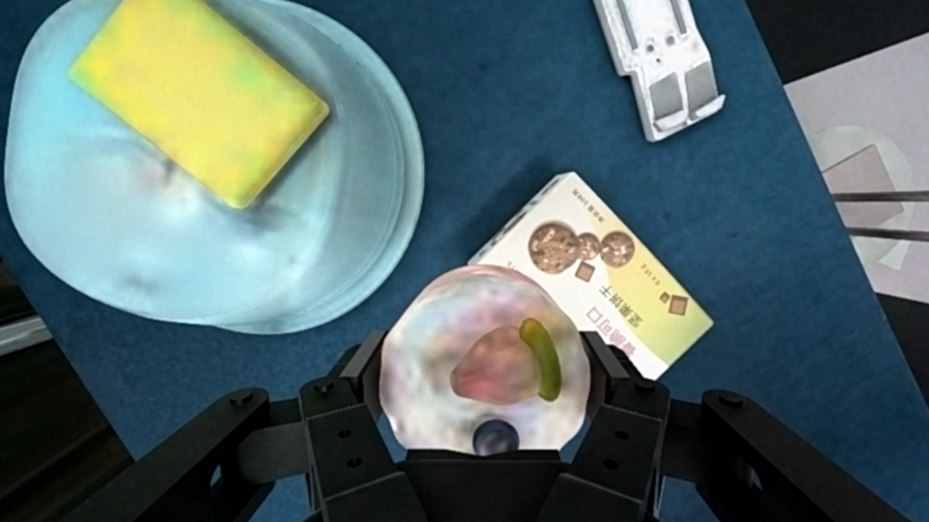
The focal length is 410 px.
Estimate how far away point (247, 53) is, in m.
0.202
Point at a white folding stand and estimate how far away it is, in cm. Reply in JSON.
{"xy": [671, 95], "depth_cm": 30.6}
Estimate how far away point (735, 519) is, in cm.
8.8
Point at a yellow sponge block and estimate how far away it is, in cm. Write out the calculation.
Location: (255, 114)
Endpoints: (154, 145), (242, 35)
Size in the image = √((242 - 154)² + (145 - 35)²) = 141 px
Real size ≈ 7.0 cm
Distance = focal length · real size / size in the image = 410 · 7.0 / 141 = 20.4 cm
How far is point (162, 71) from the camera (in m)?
0.200
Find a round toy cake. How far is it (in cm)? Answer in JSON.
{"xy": [519, 346], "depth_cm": 11.5}
